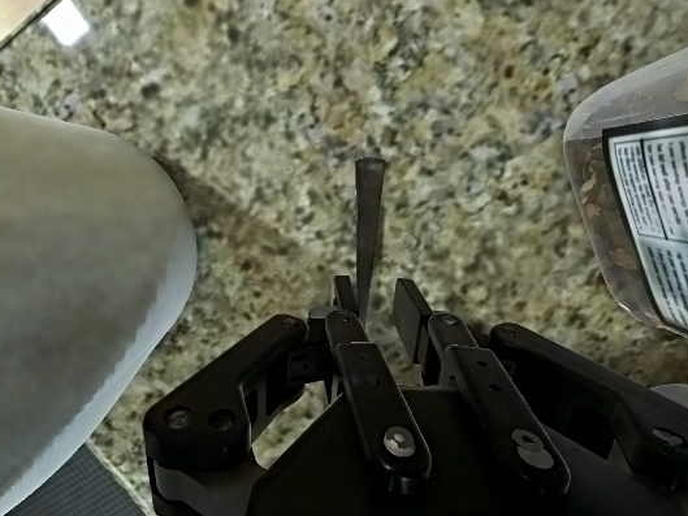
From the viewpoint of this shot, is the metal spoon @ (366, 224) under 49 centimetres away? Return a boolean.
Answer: true
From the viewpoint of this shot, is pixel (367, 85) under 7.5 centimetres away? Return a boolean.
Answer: false
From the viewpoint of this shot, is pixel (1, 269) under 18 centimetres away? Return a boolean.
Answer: true
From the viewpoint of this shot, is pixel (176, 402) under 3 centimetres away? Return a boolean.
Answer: false
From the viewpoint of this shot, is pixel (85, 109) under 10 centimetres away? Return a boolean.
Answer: false
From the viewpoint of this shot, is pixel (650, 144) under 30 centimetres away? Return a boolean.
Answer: true
